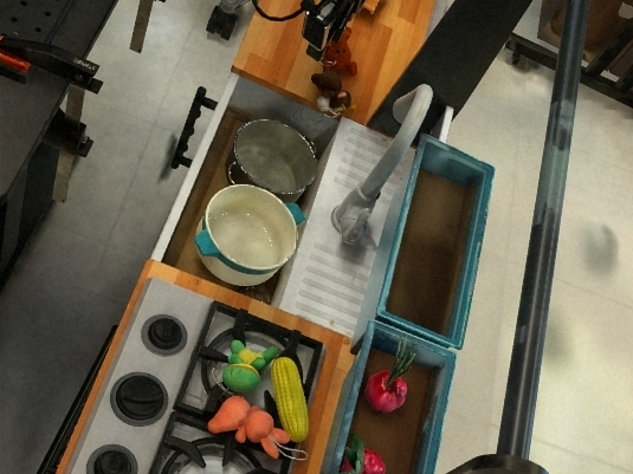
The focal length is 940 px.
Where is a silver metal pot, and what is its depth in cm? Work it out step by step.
Location: (282, 147)
Edges: (231, 145), (316, 173)
Span in pixels = sqrt((316 - 231)^2 + (173 - 145)^2) = 89 px
Physical span ≈ 12.3 cm
Depth = focal length * physical span / span in pixels = 940 * 12.3 / 89 = 129.9 cm
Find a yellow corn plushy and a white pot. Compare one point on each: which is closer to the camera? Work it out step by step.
Yellow corn plushy: pixel (298, 430), depth ≈ 100.8 cm
White pot: pixel (253, 231), depth ≈ 127.0 cm
Comparison: 100.8 < 127.0
Closer: yellow corn plushy
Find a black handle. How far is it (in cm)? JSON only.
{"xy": [201, 90], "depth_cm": 141.1}
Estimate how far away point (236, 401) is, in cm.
98.9
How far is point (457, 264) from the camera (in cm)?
107.6
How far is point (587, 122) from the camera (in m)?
2.387
